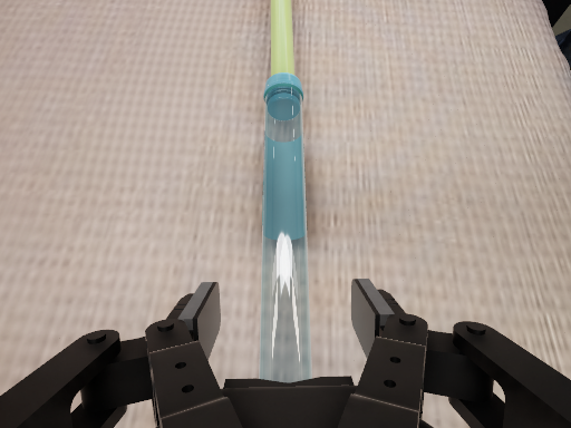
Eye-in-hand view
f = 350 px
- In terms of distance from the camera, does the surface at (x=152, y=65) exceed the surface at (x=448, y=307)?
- Yes
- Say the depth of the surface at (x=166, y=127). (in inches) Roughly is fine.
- 11 in
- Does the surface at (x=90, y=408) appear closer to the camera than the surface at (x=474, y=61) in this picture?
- Yes
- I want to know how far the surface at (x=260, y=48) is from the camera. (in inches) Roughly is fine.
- 12 in
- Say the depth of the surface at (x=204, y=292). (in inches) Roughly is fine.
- 5 in
